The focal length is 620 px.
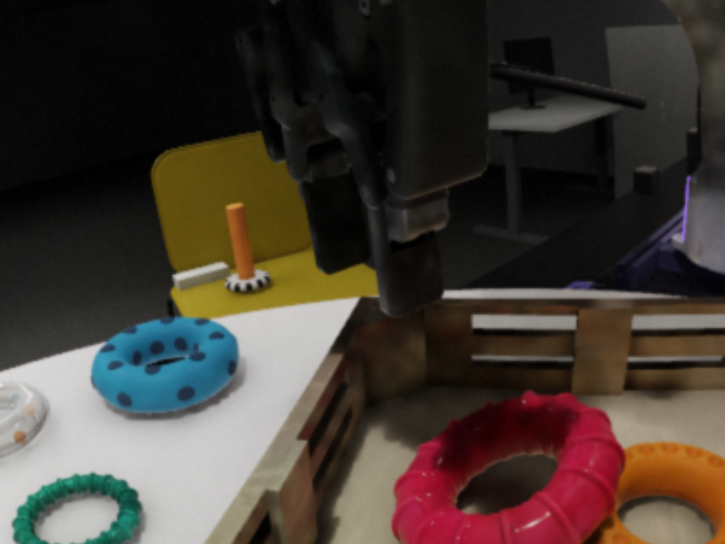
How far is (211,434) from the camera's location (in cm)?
32.8

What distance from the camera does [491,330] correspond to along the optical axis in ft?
1.12

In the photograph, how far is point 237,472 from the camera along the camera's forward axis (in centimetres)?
29.6

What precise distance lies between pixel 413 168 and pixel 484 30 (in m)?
0.04

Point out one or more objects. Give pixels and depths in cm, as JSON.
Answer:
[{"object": "orange ring", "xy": [689, 468], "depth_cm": 23.4}, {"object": "red ring", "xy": [532, 532], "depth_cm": 19.2}, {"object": "green ring", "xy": [123, 531], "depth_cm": 24.0}, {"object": "clear ring", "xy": [0, 442], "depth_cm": 29.0}, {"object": "blue ring", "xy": [204, 372], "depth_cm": 34.8}]

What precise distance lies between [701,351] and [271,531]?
0.808 ft

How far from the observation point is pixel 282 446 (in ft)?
0.75

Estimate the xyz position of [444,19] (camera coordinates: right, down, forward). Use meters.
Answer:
(0.022, -0.060, 0.142)

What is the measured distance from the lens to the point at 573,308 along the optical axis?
0.32 metres

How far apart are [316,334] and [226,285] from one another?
0.96 metres

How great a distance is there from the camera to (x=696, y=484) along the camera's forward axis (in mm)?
230

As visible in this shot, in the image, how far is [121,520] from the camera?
0.24m

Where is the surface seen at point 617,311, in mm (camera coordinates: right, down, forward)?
(135, 21, 309)

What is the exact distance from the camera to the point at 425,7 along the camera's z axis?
0.14 m

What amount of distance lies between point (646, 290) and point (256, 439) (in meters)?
0.52
